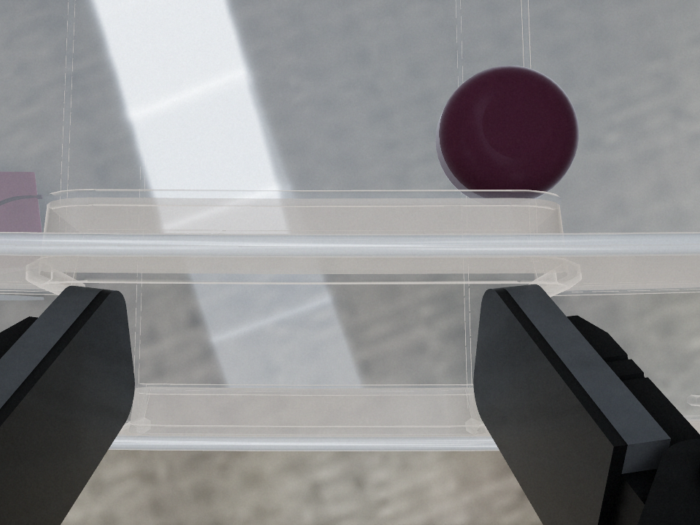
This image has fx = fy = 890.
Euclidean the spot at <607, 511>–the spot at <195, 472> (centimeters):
13
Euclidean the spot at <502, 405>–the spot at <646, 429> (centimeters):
3
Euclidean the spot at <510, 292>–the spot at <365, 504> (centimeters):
10
